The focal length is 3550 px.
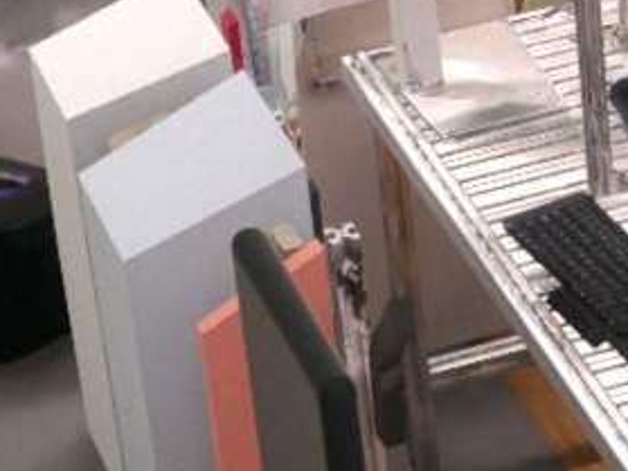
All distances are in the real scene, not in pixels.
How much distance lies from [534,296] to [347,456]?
0.578m

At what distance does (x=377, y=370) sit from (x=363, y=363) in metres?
0.146

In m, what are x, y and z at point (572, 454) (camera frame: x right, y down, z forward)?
(0.413, 0.349, 5.666)

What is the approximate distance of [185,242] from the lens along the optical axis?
4.873 meters

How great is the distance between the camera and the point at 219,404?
15.804 ft

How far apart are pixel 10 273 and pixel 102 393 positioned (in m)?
0.393

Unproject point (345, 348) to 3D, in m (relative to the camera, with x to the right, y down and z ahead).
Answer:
(0.043, 0.154, 4.859)

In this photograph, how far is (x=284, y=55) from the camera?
6425mm

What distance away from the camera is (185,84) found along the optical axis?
16.829ft

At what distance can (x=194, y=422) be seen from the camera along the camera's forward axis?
16.529 feet

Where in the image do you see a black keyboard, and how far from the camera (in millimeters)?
[581,235], 4783 millimeters

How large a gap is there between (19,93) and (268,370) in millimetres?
1944

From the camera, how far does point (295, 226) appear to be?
15.815ft

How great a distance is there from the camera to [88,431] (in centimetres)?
586.9

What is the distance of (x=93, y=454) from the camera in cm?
581.3
